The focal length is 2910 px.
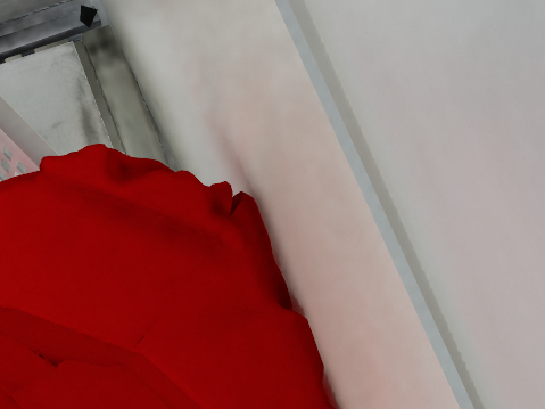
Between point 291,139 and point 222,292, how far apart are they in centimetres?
16.9

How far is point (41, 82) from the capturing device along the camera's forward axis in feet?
5.688

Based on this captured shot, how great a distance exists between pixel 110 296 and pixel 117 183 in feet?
0.185

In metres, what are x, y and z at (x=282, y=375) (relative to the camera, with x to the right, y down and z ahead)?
(0.005, 0.082, 1.398)

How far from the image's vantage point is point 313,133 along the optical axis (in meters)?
1.190

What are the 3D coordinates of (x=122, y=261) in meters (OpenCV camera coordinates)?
(-0.072, 0.027, 1.386)

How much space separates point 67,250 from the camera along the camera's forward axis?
4.527 feet

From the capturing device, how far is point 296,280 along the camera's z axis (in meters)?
1.384

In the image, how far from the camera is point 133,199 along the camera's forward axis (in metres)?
1.370

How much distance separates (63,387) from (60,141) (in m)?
0.270

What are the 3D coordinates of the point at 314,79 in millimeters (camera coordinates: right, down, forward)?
(17, -49, 1152)

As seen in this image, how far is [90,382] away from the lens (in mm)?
1463

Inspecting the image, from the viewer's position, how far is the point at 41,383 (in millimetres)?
1499

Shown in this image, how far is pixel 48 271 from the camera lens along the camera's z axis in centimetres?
137.8

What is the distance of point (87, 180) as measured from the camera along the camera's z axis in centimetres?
136.7
